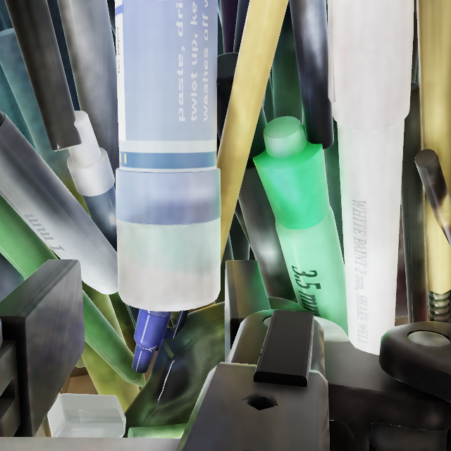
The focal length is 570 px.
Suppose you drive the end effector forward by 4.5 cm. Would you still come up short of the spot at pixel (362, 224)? no
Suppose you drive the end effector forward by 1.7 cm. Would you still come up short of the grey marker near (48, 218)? no
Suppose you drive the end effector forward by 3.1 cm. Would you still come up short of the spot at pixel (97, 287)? no
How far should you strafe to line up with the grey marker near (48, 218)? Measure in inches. left: 1.0 in
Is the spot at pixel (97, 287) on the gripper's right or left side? left
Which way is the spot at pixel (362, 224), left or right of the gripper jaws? right
